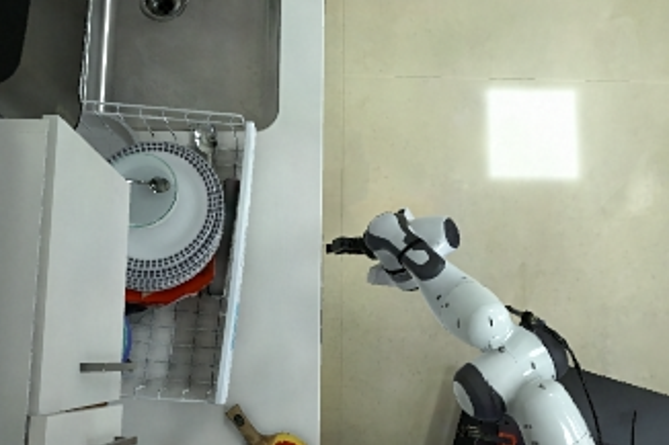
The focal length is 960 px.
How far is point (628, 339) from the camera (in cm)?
295.2
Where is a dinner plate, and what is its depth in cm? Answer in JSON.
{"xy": [220, 210], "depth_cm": 195.1}
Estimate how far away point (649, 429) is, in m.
2.087
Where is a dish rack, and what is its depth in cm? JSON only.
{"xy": [101, 126], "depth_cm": 204.3}
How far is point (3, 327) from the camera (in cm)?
106.7
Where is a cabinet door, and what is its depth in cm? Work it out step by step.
Position in the image: (89, 263)
Edges: (81, 407), (95, 149)
Size in the image = sqrt((95 - 81)^2 + (407 - 149)^2) = 258 px
Real size ≈ 34.3 cm
Depth = focal length * real size / size in the image = 960 * 34.3 / 258 = 127.6 cm
